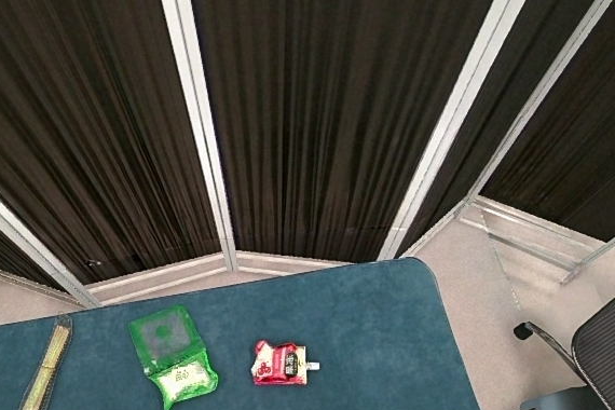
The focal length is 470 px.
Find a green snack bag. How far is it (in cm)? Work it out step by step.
Location: (168, 340)
Opposite edges: (142, 370), (202, 341)
Span in the image = sqrt((202 - 142)^2 + (370 - 341)^2) = 67 px
Actual span ≈ 13.5 cm
Depth = focal length * actual span / span in the image = 470 * 13.5 / 67 = 94.7 cm
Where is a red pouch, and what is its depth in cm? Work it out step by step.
Location: (285, 367)
Opposite edges: (254, 362), (308, 362)
Span in the image = 308 - 254 = 54 px
Actual span ≈ 11.0 cm
Depth = focal length * actual span / span in the image = 470 * 11.0 / 54 = 95.7 cm
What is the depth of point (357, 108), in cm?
98.8
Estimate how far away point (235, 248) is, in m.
1.69
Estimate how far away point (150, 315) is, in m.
1.02
